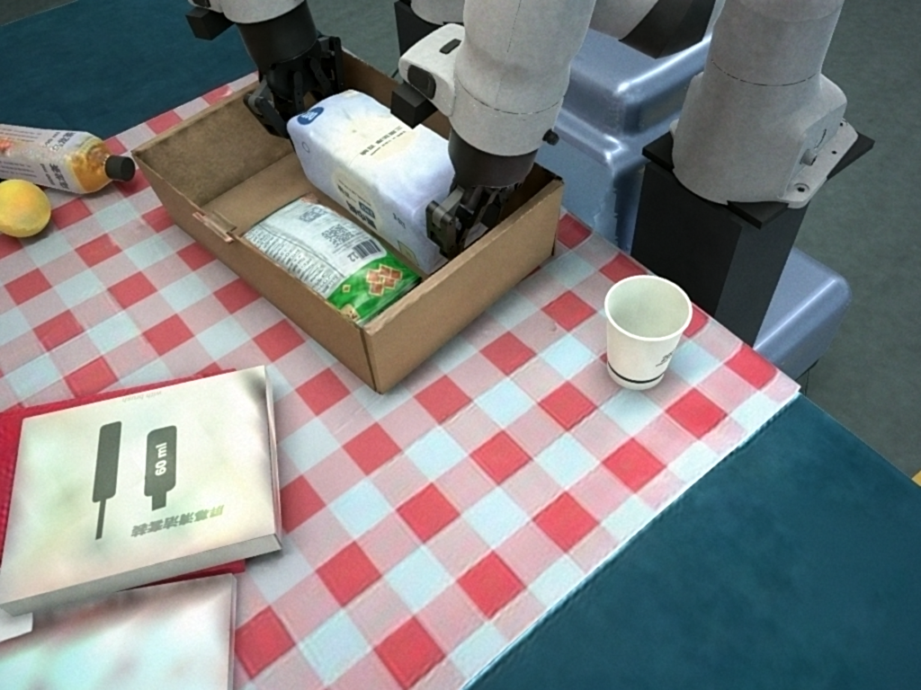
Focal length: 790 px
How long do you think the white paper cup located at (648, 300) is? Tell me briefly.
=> close to 10.3cm
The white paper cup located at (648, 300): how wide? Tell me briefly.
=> It's about 6.9cm across.
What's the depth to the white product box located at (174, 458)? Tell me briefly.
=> It's about 65.7cm away.
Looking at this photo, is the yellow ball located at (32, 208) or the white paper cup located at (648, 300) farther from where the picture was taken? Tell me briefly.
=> the yellow ball
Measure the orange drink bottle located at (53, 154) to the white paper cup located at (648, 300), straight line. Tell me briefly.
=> About 67.5cm apart.
